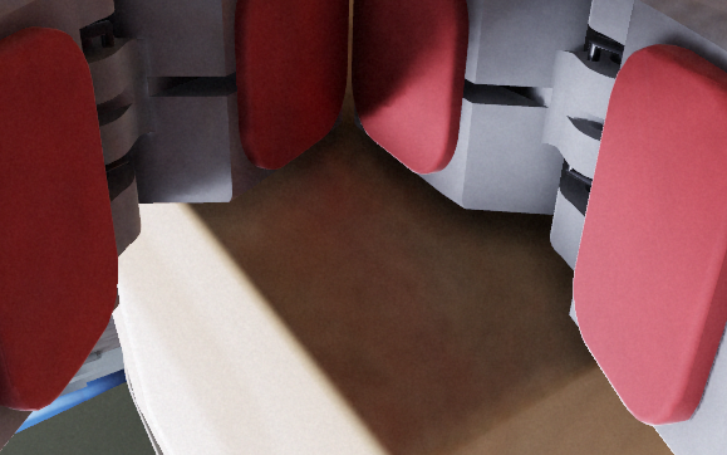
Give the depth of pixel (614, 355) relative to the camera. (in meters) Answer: Roughly 0.07 m.
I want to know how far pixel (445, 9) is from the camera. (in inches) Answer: Roughly 4 in.
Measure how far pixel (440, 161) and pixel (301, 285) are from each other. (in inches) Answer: Roughly 1 in.
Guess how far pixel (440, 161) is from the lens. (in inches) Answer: Roughly 4 in.
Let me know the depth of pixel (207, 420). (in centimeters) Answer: Roughly 14 cm.
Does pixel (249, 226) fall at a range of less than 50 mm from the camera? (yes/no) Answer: No.
